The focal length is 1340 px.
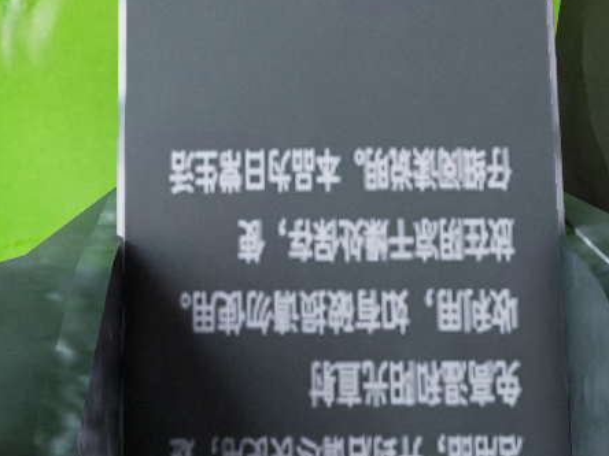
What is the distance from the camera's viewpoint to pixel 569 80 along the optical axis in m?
0.625

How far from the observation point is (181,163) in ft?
0.364

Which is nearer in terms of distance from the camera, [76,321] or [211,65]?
[76,321]

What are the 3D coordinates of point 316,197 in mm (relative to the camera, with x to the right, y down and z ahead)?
(1, -2, 111)

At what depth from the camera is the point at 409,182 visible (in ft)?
0.365

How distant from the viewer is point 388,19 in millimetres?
114

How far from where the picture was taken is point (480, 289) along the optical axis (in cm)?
11.0

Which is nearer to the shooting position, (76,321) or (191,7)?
(76,321)

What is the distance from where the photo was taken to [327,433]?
4.20 inches

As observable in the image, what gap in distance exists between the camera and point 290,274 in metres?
0.109

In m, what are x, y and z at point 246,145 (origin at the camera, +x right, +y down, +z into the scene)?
(-0.005, -0.007, 0.111)

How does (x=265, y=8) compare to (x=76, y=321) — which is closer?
(x=76, y=321)

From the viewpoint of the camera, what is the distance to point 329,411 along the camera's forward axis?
0.352 ft

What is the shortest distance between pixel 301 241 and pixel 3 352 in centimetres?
3.0

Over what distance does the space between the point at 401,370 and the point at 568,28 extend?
534 mm

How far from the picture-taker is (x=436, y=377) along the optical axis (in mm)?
108

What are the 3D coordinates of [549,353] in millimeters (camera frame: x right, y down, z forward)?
(20, 10, 109)

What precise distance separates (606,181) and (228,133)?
539 millimetres

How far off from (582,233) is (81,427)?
48 mm

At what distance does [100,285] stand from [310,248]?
20 mm
